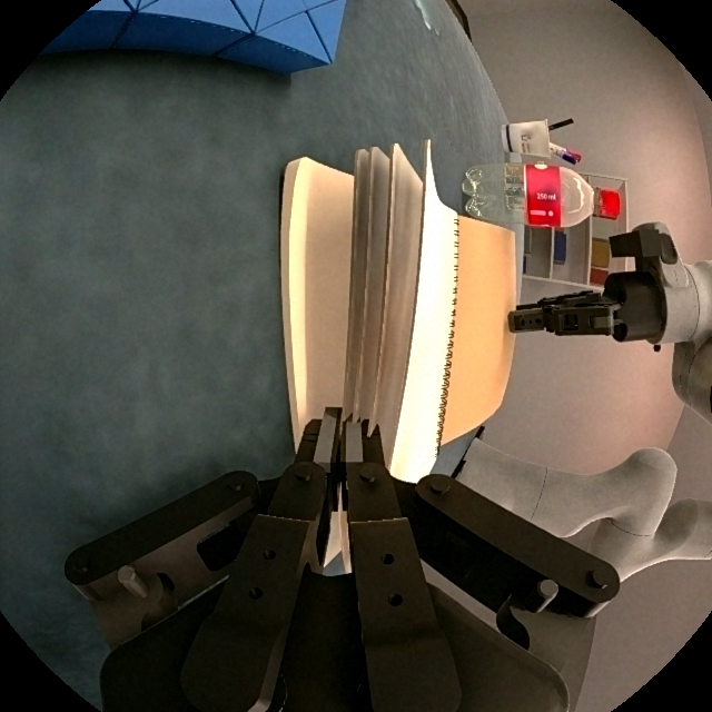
point (304, 243) range from camera (mm):
98
point (606, 508)/the spiral notebook seen at (406, 343) farther from lens:
point (606, 508)
the white paper cup seen at (539, 140)/point (269, 216) farther from lens:
white paper cup seen at (539, 140)
farther object (the clear plastic bottle seen at (550, 206) | point (62, 313)):
clear plastic bottle seen at (550, 206)
excess range of point (293, 414) relative to point (172, 405) (mm):
40
